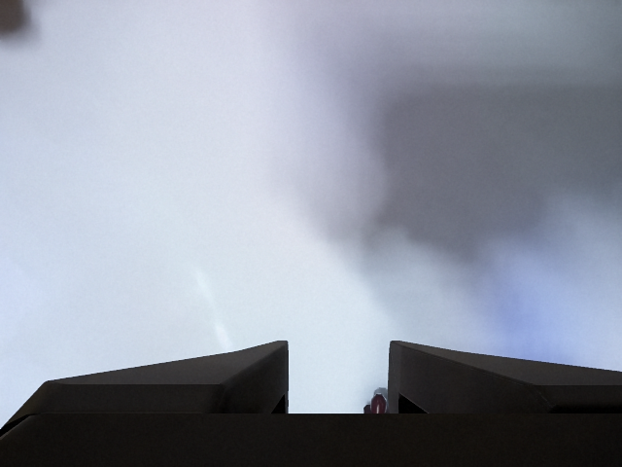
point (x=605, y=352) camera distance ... 19 cm
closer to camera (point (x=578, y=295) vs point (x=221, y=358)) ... Point (x=221, y=358)
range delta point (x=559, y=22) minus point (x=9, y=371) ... -3 cm
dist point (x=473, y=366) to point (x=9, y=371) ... 18 cm
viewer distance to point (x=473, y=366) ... 7 cm
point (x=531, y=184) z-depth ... 17 cm
